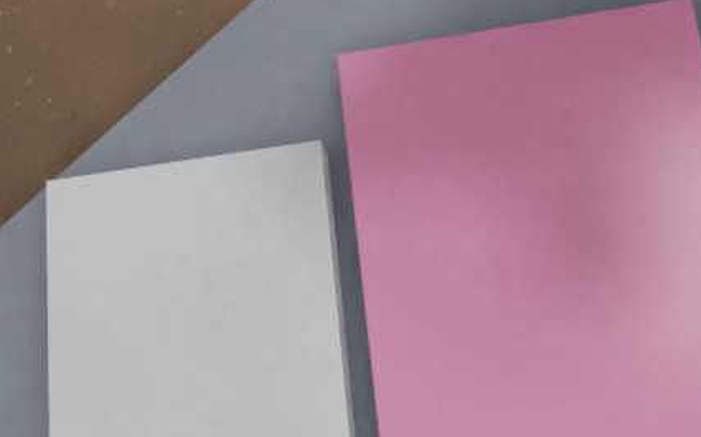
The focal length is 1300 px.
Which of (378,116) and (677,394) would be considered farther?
(378,116)

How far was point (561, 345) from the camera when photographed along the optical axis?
43.6 cm

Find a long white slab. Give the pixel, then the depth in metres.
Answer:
(170, 345), 0.455 metres

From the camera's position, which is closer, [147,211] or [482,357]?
[482,357]

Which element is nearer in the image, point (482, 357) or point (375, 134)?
point (482, 357)

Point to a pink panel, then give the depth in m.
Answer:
[533,234], 0.450 m

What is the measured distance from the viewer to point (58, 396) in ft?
1.489

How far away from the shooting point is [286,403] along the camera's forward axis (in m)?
0.442

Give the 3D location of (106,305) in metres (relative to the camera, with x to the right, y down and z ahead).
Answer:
(-0.087, 0.031, 0.463)

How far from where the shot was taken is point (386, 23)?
505 mm

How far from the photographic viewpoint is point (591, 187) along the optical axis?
0.454 metres

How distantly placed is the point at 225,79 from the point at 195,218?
0.213ft

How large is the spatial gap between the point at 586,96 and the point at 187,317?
6.36 inches

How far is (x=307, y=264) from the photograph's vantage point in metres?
0.458

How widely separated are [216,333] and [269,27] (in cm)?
13.0

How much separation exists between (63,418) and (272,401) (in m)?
0.074

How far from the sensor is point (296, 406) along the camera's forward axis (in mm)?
441

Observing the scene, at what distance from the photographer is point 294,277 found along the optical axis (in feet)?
1.500

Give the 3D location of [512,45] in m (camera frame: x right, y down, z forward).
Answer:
(0.059, -0.063, 0.477)
